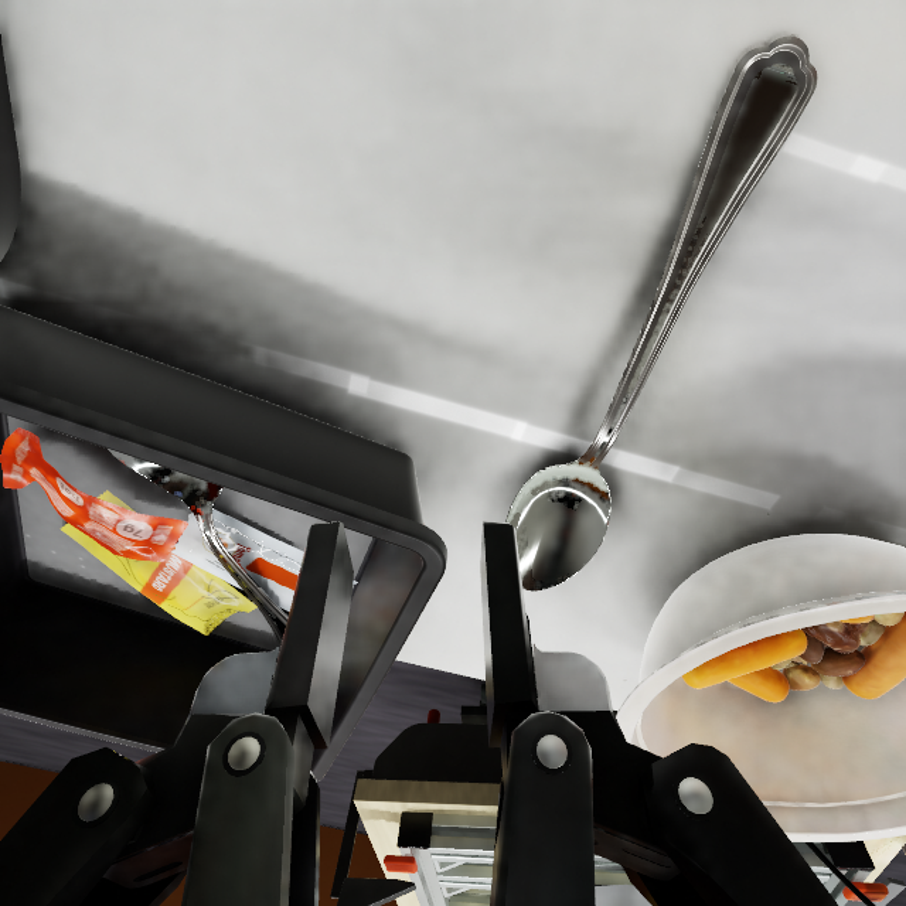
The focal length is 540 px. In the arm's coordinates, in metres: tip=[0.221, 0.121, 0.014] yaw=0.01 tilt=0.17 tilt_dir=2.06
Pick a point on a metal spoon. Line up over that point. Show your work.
Metal spoon: pixel (746, 136)
Going straight down, the gripper lands at: (447, 387)
Gap right in the image: about 0.072 m
Gap up in the image: about 0.072 m
Image right, in the arm's axes = (cos(yaw), sin(yaw)) = (cos(0.01), sin(0.01)) = (1.000, 0.010)
Image up, in the arm's axes = (-sin(yaw), cos(yaw)) = (-0.010, 1.000)
Move = gap right * image right + gap up * image up = 0.072 * (1.000, 0.010) + 0.072 * (-0.010, 1.000) = (0.071, 0.073) m
New position = tip + move = (0.221, 0.121) + (0.071, 0.073) = (0.292, 0.194) m
Distance to move = sqrt(0.071^2 + 0.073^2) = 0.102 m
Lined up before the move (within 0.02 m)? 0.102 >= 0.02, so no
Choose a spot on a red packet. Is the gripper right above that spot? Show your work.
Red packet: pixel (77, 504)
Going straight down, the gripper lands at: (447, 387)
Gap right in the image: about -0.126 m
Gap up in the image: about -0.038 m
Image right, in the arm's axes = (cos(yaw), sin(yaw)) = (cos(0.01), sin(0.01)) = (1.000, 0.010)
Image up, in the arm's axes = (-sin(yaw), cos(yaw)) = (-0.010, 1.000)
Move = gap right * image right + gap up * image up = -0.126 * (1.000, 0.010) + (-0.038) * (-0.010, 1.000) = (-0.126, -0.039) m
New position = tip + move = (0.221, 0.121) + (-0.126, -0.039) = (0.095, 0.082) m
Distance to move = sqrt((-0.126)^2 + (-0.039)^2) = 0.132 m
Lined up (within 0.02 m)? 0.132 >= 0.02, so no
